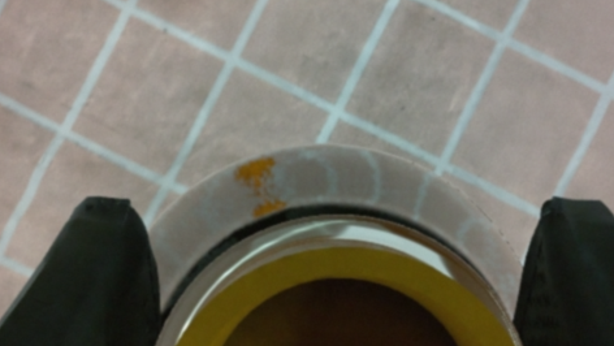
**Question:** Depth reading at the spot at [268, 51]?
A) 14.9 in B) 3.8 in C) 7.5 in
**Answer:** A

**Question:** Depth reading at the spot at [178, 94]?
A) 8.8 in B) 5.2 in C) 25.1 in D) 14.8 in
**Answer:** D

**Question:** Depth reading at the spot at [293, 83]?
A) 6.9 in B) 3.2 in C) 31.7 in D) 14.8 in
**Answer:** D

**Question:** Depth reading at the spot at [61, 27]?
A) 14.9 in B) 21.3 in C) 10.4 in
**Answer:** A

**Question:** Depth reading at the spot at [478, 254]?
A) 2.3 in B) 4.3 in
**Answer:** B

